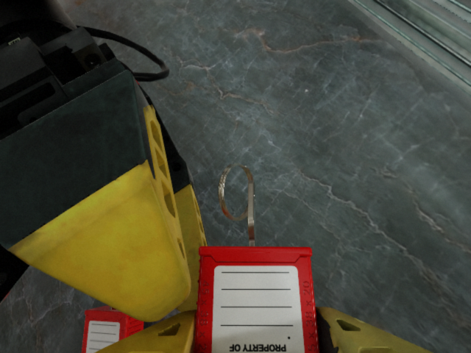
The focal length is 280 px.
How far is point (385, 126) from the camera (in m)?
0.202
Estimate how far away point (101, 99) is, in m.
0.078
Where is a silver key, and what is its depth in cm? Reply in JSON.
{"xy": [252, 198], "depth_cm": 10.0}
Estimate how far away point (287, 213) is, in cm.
20.2
